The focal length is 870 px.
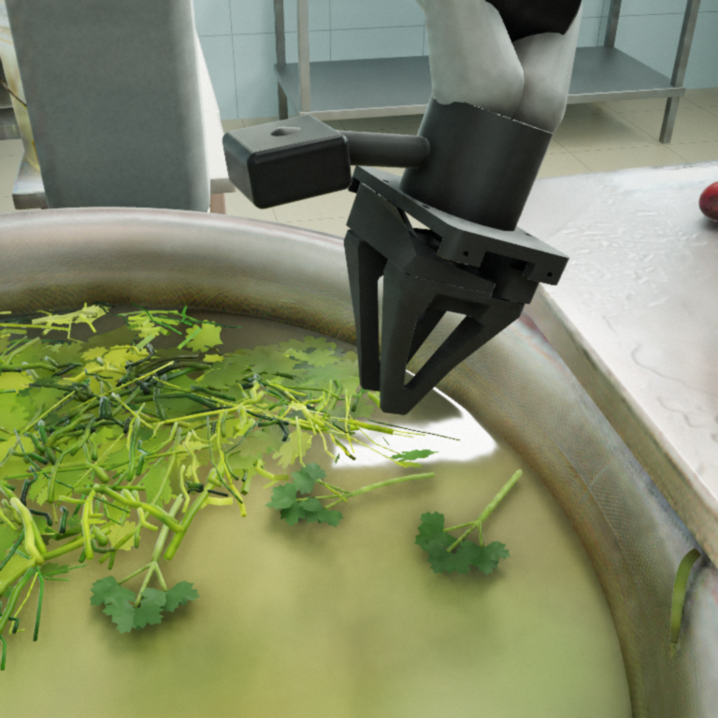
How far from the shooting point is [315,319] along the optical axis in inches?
24.01

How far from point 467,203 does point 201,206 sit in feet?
1.987

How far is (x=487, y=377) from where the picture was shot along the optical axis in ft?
1.729

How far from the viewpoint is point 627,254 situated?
0.519 meters

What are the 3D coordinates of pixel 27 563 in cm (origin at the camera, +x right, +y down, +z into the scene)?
(-16.1, 9.9, 42.1)

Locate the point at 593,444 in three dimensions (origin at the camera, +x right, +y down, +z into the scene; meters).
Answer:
(0.123, 0.045, 0.456)

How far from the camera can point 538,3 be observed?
1.214 feet

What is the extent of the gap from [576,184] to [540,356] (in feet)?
0.561

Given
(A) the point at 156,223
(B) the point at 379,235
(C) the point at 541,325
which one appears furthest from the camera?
(A) the point at 156,223

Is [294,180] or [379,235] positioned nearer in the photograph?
[294,180]

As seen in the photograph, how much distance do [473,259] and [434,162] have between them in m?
0.050

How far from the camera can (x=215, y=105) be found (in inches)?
57.90

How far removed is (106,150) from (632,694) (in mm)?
720

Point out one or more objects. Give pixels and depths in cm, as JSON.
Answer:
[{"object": "coriander sprig", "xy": [285, 496], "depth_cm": 46.0}, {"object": "coriander handful", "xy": [163, 391], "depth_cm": 54.3}]

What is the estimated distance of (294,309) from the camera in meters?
0.615

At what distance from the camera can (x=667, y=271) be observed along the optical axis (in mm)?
500

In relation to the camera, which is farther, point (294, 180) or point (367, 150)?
point (367, 150)

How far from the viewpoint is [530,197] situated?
0.594 metres
